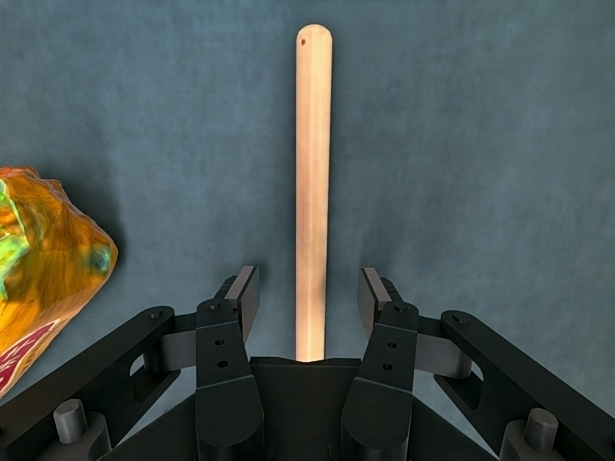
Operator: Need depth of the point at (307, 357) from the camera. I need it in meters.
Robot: 0.160 meters.
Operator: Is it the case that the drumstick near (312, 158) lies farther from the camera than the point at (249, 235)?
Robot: No.
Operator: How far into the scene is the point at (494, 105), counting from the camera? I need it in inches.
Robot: 5.6 inches.
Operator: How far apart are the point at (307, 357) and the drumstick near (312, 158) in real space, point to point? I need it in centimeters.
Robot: 10.1 centimeters.
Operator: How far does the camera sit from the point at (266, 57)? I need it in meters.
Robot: 0.138 meters.
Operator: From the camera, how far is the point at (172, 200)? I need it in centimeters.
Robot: 15.6 centimeters.
